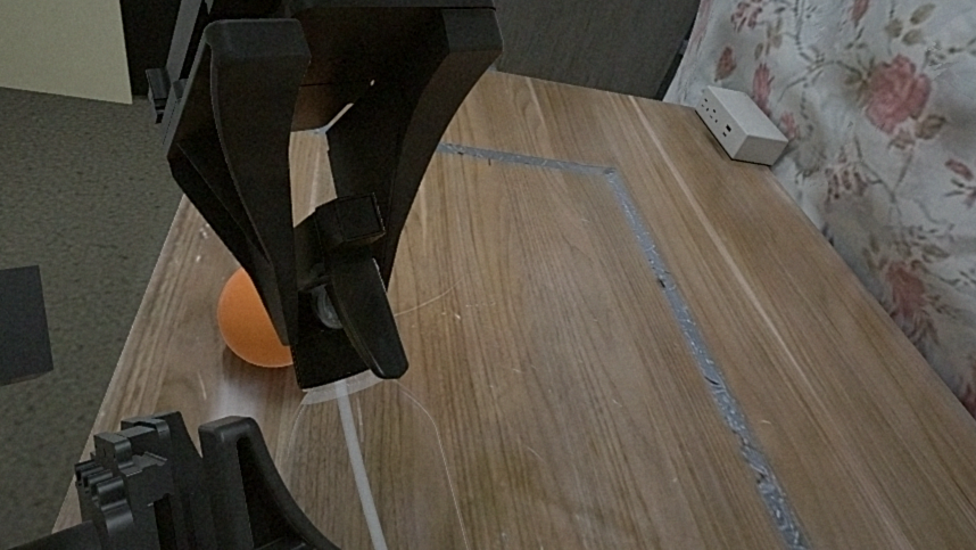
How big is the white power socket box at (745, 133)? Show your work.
Real size ~ 15.0 cm
Opposite edges: (705, 89), (772, 163)
Size in the image = sqrt((772 - 705)**2 + (163 - 89)**2) = 100 px
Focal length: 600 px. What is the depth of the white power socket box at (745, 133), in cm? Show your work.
Distance = focal length * real size / size in the image = 600 * 15.0 / 100 = 90.0 cm
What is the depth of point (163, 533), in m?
0.178
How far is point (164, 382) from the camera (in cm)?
39.1
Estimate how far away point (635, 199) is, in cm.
69.7
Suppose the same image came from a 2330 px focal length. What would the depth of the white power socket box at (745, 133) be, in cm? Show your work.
Distance = focal length * real size / size in the image = 2330 * 15.0 / 100 = 349.5 cm
